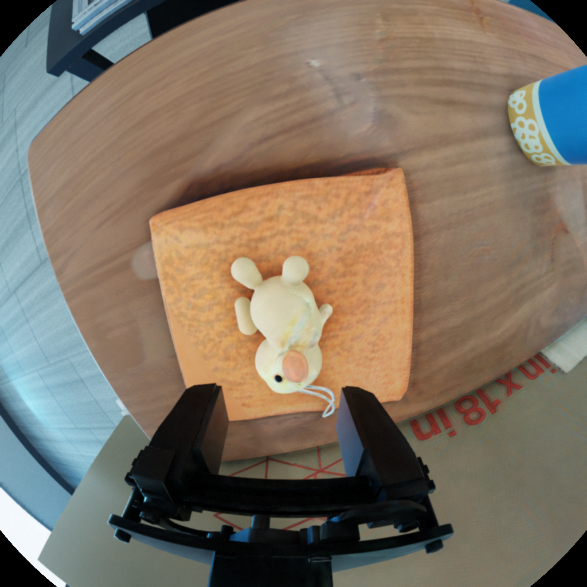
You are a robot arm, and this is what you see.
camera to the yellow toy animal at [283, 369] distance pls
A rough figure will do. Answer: It's about 12 centimetres away.
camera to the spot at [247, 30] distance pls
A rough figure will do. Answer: It's about 10 centimetres away.
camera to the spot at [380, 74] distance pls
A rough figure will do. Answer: It's about 11 centimetres away.
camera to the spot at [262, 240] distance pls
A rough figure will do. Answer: It's about 13 centimetres away.
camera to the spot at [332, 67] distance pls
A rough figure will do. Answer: It's about 11 centimetres away.
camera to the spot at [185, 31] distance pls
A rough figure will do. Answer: It's about 9 centimetres away.
